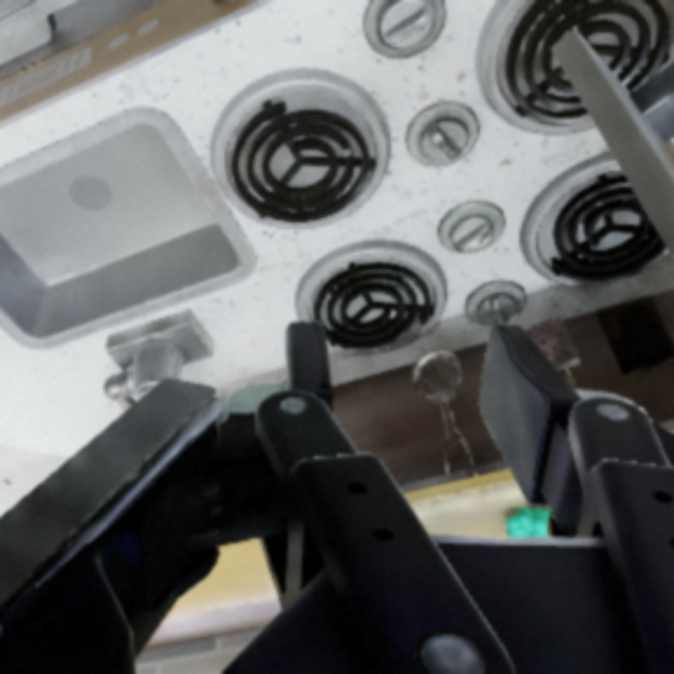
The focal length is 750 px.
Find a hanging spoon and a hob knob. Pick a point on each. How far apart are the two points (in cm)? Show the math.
Hanging spoon: at (445, 370), depth ≈ 64.9 cm
Hob knob: at (406, 22), depth ≈ 48.1 cm
Offset in the image plane ≈ 24.0 cm
Depth offset = 64.9 − 48.1 = 16.8 cm
Total distance = √(offset in the image plane² + depth offset²) = √(24.0² + 16.8²) = 29.3 cm
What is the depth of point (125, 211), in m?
0.69
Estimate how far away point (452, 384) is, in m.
0.64
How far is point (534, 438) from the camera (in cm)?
13.6
